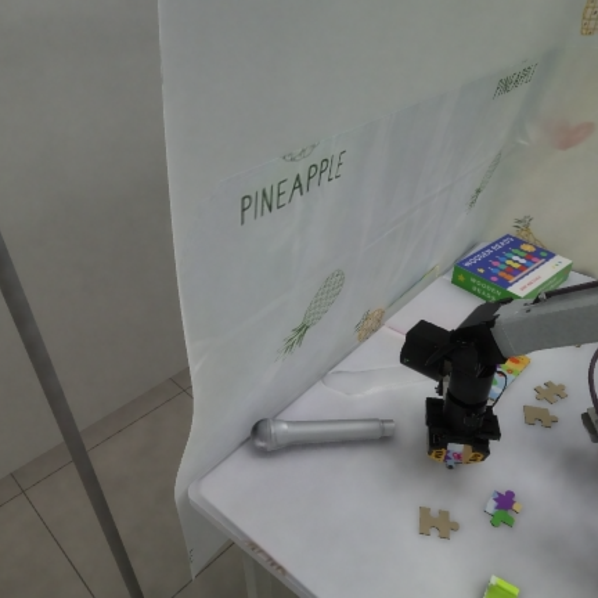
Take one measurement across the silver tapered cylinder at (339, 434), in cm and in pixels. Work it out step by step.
Real span ≈ 23.6 cm
Edge pixels: (250, 434), (392, 434)
Span in the image = 392 - 250 = 142 px
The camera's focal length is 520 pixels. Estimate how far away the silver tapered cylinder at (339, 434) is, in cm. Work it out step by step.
Distance from the camera = focal length × real span / span in the image = 520 × 23.6 / 142 = 86.4 cm
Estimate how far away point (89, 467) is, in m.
0.792
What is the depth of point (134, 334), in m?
1.822
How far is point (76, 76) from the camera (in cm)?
133.5
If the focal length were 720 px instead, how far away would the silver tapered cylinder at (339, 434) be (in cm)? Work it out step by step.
Distance from the camera = focal length × real span / span in the image = 720 × 23.6 / 142 = 119.7 cm
